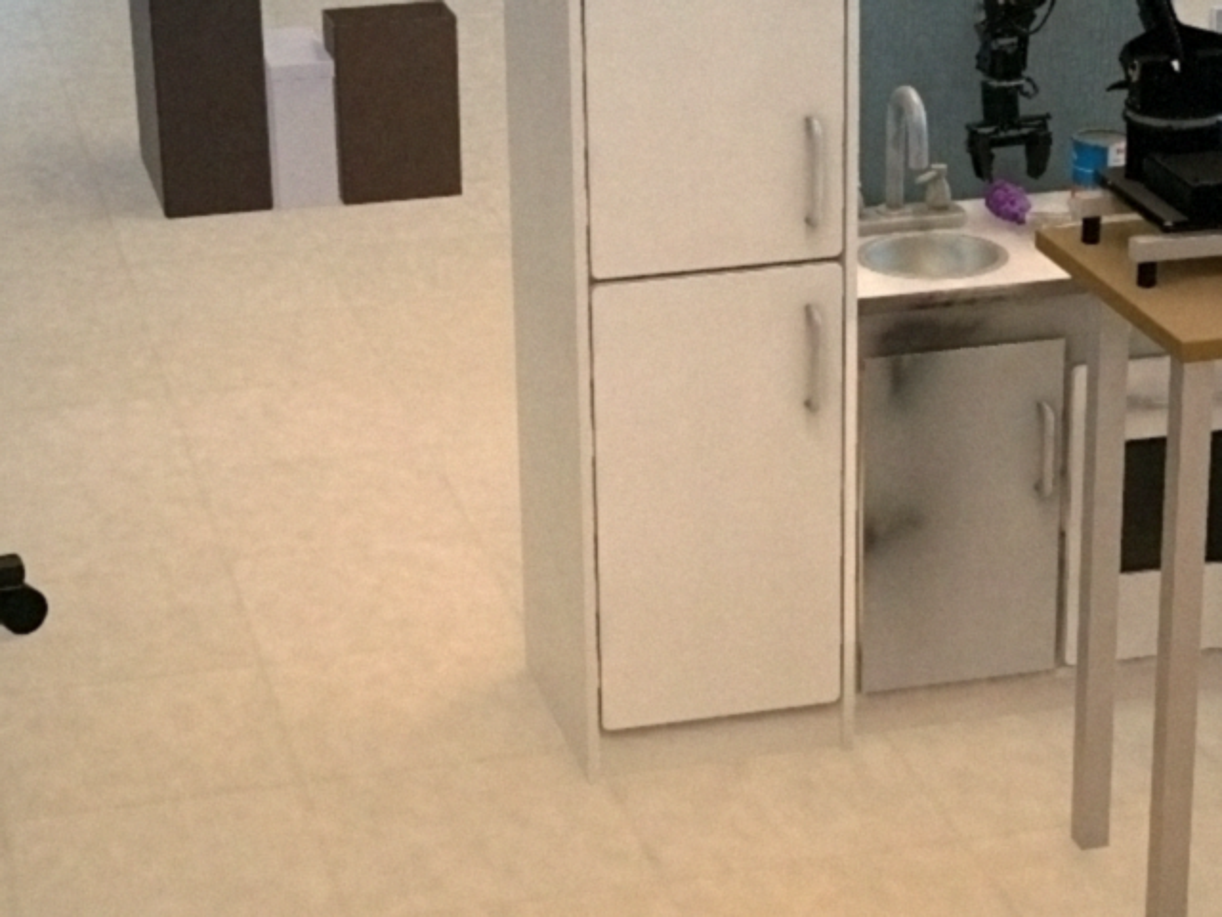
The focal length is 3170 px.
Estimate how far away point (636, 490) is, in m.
3.198
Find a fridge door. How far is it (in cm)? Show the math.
Position in the image: (734, 533)
Edge pixels: (593, 498), (842, 491)
Span in the image = sqrt((842 - 593)^2 + (498 - 491)^2) = 249 px
Real span ≈ 26.2 cm
Distance from the camera = focal length * real span / span in the image = 3170 * 26.2 / 249 = 333.6 cm
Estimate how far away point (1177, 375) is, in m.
2.783
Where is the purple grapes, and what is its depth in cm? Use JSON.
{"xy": [1016, 205], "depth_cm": 341.1}
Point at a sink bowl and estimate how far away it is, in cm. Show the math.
Position in the image: (965, 256)
Edge pixels: (933, 231), (933, 278)
Span in the image = 278 - 231 = 47 px
Real span ≈ 5.0 cm
Distance from the camera = focal length * real span / span in the image = 3170 * 5.0 / 47 = 337.2 cm
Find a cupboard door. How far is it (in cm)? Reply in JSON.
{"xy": [955, 484], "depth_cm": 329.0}
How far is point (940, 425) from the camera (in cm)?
326.2
